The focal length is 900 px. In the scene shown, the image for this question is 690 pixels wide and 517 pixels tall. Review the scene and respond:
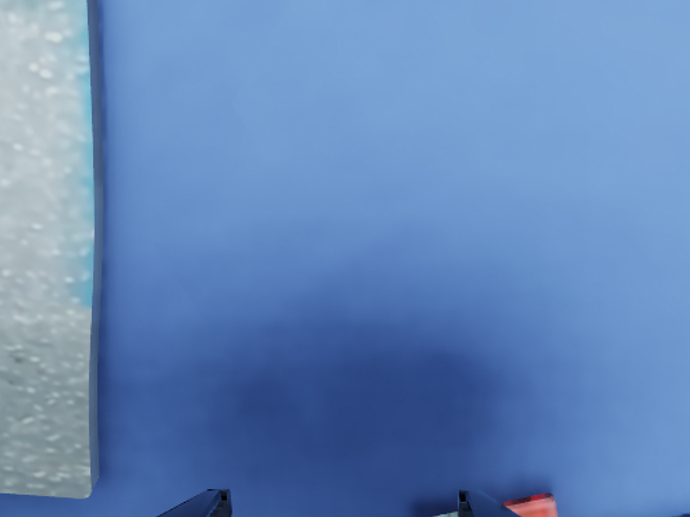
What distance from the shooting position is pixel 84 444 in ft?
0.566

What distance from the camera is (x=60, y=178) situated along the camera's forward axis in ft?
0.503

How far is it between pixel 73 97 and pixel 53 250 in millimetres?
27

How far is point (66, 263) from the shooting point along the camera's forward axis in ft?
0.522

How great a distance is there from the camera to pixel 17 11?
144mm

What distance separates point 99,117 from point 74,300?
0.033m

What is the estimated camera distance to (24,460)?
174mm

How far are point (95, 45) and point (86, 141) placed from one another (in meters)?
0.015

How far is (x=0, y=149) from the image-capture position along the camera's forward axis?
15.2 cm

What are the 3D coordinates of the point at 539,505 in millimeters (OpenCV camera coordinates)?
(39, 50, 181)

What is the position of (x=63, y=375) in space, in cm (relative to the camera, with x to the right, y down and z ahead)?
(-5.2, 2.2, 16.7)

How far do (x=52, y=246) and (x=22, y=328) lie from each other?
1.7 centimetres

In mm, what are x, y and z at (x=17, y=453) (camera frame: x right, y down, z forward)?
(-62, 37, 174)

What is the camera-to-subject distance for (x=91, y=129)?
150 millimetres

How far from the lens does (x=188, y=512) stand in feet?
0.411

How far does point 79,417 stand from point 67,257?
0.032m

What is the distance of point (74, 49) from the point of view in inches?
5.73
